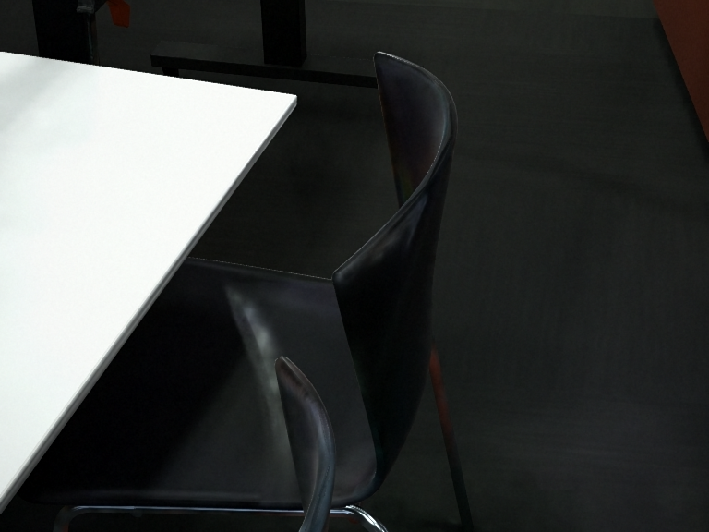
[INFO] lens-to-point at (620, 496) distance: 2.48 meters.
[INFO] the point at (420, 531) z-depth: 2.42 meters.
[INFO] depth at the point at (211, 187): 1.83 meters.
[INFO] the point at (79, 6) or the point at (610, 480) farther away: The point at (610, 480).
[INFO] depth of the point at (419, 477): 2.52 meters.
